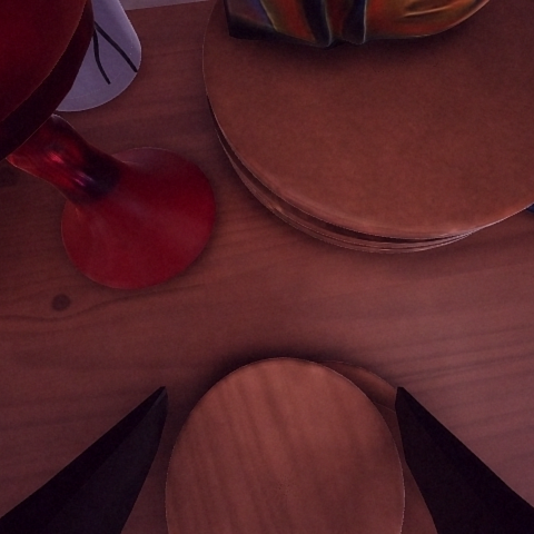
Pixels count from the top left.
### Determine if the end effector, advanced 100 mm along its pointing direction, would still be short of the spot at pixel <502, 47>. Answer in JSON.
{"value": false}

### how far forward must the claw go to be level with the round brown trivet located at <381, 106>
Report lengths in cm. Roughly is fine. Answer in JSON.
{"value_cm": 6}

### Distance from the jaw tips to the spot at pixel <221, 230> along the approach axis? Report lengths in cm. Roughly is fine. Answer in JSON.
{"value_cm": 6}

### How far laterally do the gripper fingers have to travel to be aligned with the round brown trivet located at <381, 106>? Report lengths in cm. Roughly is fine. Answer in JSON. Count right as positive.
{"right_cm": 4}

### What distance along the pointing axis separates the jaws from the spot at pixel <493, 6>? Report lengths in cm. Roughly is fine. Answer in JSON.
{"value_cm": 10}

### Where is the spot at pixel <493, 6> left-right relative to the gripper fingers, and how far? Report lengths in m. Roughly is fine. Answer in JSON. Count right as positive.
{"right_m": 0.11}

